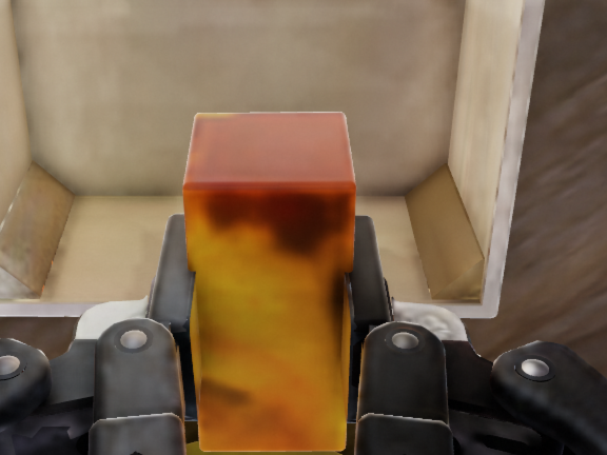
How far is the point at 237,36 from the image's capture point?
0.262m

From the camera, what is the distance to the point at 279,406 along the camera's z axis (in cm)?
18.0

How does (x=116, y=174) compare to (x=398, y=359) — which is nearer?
(x=398, y=359)

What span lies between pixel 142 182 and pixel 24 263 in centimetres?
5.3

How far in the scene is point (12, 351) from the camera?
0.460ft

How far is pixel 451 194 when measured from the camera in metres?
0.269

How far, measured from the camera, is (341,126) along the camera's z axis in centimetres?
17.5

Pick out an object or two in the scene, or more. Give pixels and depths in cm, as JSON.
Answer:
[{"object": "orange block", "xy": [265, 373], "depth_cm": 17.6}]

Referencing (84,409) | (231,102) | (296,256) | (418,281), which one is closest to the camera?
(84,409)

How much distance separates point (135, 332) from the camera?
14.4 centimetres

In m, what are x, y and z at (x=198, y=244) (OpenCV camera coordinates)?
(-0.018, 0.003, 0.161)

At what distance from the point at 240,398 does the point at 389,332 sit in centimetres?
4.4

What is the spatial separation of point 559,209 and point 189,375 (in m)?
0.176

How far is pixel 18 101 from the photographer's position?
263mm

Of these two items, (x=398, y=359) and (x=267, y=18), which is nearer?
(x=398, y=359)

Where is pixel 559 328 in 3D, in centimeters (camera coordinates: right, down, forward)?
(8.5, 3.3, 32.3)

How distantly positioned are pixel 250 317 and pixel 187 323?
0.019m

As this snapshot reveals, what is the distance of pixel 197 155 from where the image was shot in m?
0.165
